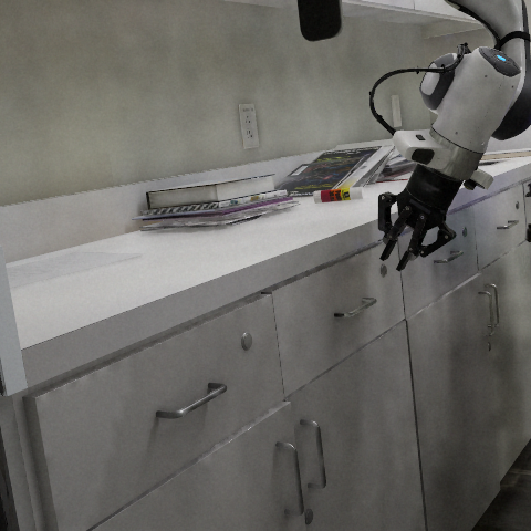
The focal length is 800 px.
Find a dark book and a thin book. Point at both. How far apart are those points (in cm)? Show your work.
Dark book: pixel (252, 186), depth ~ 176.5 cm
Thin book: pixel (235, 200), depth ~ 167.1 cm
Gap in the image plane ~ 5.3 cm
Depth gap = 176.5 - 167.1 = 9.4 cm
Straight-line distance = sqrt(gap in the image plane**2 + depth gap**2) = sqrt(5.3**2 + 9.4**2) = 10.8 cm
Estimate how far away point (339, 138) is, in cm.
259.5
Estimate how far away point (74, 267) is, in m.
1.28
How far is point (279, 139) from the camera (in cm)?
228.5
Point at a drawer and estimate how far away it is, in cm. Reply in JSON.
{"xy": [306, 309], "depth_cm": 121.4}
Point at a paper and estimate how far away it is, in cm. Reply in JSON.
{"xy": [64, 261], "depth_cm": 136.0}
